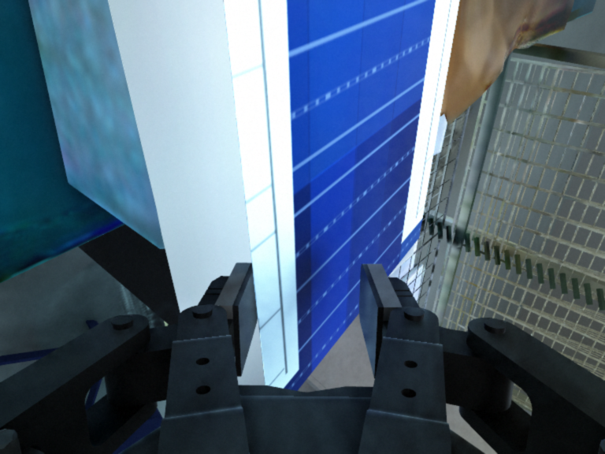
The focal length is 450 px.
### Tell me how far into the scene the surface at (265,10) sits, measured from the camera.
10.8 centimeters

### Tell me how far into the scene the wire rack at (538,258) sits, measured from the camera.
112.9 centimeters

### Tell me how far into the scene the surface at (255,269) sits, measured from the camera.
14.3 centimeters

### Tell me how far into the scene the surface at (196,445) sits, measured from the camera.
6.2 centimeters

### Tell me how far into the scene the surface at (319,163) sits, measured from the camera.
15.4 centimeters

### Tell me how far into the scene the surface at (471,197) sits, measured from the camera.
114.6 centimeters

